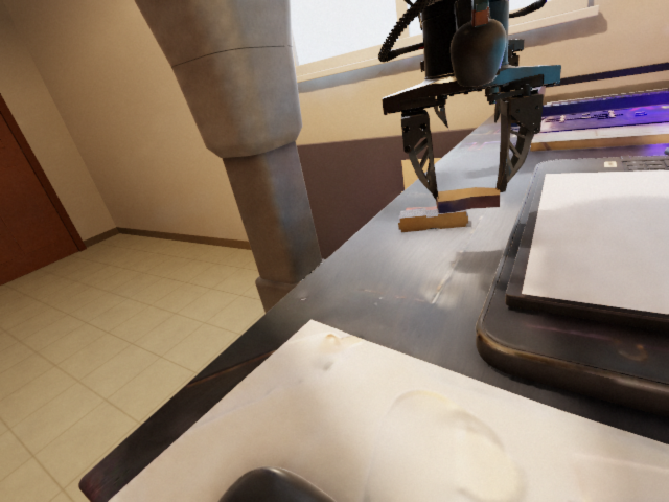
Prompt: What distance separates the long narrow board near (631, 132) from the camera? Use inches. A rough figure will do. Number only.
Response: 25

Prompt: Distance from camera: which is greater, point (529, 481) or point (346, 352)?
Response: point (346, 352)

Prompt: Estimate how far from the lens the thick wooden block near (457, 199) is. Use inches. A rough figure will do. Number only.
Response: 13

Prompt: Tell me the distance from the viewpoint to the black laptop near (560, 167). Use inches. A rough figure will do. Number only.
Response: 19

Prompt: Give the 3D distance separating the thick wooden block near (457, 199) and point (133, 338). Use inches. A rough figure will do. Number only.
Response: 74

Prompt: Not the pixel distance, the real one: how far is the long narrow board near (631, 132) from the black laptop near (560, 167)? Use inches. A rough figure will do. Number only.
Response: 12

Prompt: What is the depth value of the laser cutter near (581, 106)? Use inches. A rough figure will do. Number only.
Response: 26

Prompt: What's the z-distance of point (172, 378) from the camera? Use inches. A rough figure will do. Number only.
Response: 56

